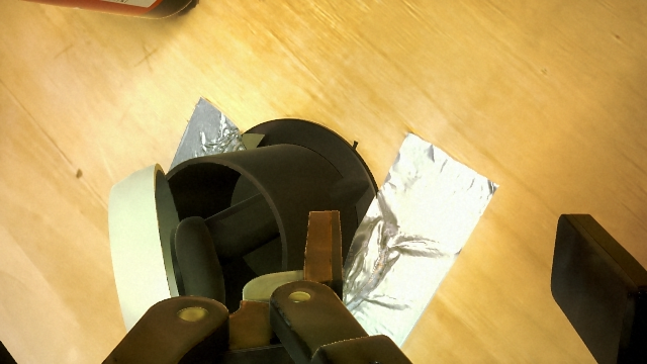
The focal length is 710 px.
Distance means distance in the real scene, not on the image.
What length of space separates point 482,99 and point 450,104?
15 mm

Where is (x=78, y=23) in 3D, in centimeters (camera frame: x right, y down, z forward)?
(-14.8, -9.6, 43.0)

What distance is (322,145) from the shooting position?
35.2 centimetres

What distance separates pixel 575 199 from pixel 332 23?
141 mm

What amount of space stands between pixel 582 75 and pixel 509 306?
10.6 centimetres

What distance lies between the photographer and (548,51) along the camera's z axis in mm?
299

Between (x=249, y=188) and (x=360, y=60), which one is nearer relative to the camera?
(x=360, y=60)

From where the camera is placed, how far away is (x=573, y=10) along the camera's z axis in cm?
29.2

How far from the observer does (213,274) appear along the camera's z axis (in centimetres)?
29.5

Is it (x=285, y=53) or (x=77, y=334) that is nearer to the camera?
(x=285, y=53)

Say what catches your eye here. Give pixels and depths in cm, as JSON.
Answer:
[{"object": "silver tape strip", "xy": [405, 263], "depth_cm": 34.1}]

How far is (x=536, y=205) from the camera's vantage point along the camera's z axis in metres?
0.308

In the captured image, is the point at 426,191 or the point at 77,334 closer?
the point at 426,191

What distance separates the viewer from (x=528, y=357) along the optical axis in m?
0.317

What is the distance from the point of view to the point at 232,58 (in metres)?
0.378

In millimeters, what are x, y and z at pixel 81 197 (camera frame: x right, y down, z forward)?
(-152, 10, 445)

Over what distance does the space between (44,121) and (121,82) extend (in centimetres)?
7.2

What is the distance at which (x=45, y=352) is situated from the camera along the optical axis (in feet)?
1.565
